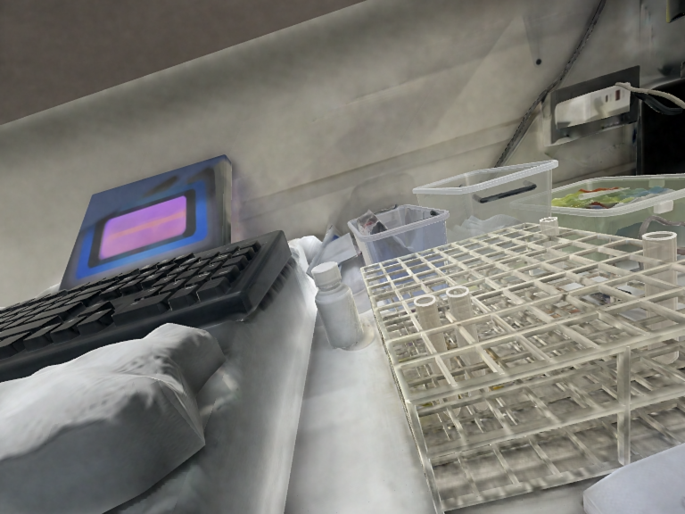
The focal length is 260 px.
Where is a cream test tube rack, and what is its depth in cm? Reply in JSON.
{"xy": [604, 377], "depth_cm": 15.8}
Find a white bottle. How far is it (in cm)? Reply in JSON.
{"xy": [328, 301], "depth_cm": 24.8}
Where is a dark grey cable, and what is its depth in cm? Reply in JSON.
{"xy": [584, 38], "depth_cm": 37.9}
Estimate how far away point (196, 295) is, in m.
0.162
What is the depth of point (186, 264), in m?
0.230
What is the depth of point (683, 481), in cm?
9.4
